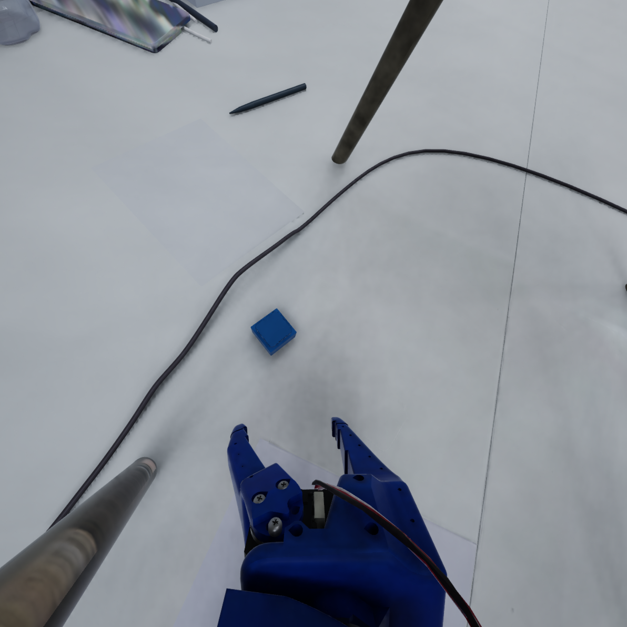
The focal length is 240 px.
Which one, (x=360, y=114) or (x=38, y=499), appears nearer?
(x=38, y=499)

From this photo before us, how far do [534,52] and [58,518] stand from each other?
1066 mm

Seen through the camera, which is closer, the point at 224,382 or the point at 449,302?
the point at 224,382

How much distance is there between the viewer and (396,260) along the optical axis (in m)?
0.304

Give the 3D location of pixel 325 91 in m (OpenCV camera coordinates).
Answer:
(0.018, -0.367, 0.391)

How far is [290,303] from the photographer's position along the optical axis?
264 mm

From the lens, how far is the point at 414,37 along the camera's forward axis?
19.2 centimetres

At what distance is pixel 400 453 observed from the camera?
233mm

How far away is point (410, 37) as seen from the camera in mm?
192

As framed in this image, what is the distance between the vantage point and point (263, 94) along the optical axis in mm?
367

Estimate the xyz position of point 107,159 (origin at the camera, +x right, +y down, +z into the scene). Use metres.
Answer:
(-0.255, -0.190, 0.288)

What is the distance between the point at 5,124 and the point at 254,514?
0.508m

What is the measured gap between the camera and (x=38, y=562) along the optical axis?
0.189 feet

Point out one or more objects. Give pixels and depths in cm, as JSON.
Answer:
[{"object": "pen", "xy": [269, 97], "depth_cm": 35.6}, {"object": "blue block", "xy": [277, 336], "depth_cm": 22.6}, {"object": "black cable", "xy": [242, 269], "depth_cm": 23.2}]

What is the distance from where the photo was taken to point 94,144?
292 millimetres

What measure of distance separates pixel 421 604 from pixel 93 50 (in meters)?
0.661

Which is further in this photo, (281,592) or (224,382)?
(224,382)

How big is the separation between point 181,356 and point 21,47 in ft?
1.709
